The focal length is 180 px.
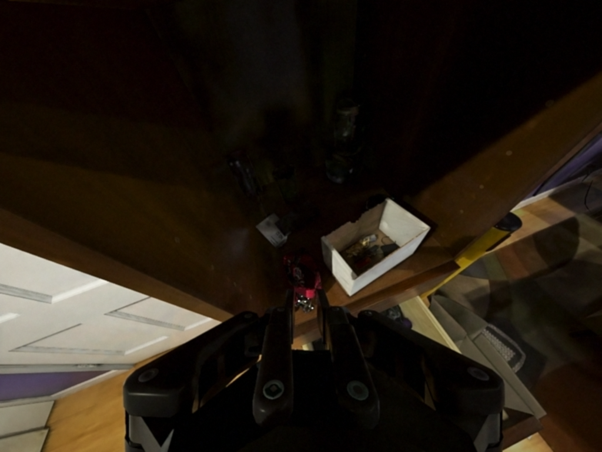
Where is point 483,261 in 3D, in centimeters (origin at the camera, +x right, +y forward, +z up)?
(135.2, 133.5, -25.9)

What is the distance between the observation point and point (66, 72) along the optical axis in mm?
94

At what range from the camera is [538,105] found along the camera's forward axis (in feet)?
0.55

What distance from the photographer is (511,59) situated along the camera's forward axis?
172 millimetres

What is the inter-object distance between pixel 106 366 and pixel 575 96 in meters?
2.02

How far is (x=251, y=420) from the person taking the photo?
0.05 m

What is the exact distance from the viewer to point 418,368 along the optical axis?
8.8 centimetres

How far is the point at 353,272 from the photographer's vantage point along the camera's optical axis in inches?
9.68

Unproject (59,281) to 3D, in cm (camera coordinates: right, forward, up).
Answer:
(-78.3, 58.5, -18.0)

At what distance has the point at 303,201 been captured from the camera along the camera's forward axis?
461 mm

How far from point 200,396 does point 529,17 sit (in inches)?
13.89

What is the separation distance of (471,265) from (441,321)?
61.4cm

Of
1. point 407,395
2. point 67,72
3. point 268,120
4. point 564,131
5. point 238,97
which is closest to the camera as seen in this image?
point 407,395

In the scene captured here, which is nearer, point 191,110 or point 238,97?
point 191,110

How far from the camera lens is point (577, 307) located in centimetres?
109.2

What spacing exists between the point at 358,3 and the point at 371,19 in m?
0.05

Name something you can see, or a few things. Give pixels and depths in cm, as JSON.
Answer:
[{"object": "white open box", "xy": [349, 233], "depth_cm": 32.9}, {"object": "jar", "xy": [345, 110], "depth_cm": 36.5}, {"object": "glass", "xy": [280, 173], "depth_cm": 43.4}, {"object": "dark rounded container", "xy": [338, 163], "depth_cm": 43.2}, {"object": "dark rectangular block", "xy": [305, 209], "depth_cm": 43.4}, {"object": "pink collar", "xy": [290, 259], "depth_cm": 35.0}]

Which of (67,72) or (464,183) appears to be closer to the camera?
(67,72)
